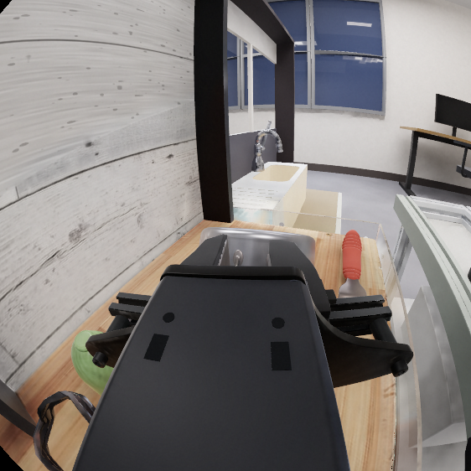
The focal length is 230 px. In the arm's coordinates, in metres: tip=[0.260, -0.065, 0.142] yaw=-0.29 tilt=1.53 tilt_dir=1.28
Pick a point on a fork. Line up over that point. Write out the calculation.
Fork: at (352, 273)
Going straight down, the gripper lands at: (255, 347)
Error right in the picture: about 0.088 m
Error up in the picture: about 0.068 m
Picture right, in the arm's axes = (cos(yaw), sin(yaw)) = (cos(-0.29), sin(-0.29)) = (0.958, -0.286)
Picture up, in the arm's axes = (-sin(yaw), cos(yaw)) = (0.286, 0.958)
Move = error right * picture right + error up * picture up = 0.088 * (0.958, -0.286) + 0.068 * (0.286, 0.958) = (0.104, 0.040) m
Target = tip + move = (0.260, -0.065) + (0.104, 0.040) = (0.364, -0.025) m
Length of the move = sqrt(0.104^2 + 0.040^2) = 0.111 m
Lined up already (within 0.02 m)? 0.111 >= 0.02, so no
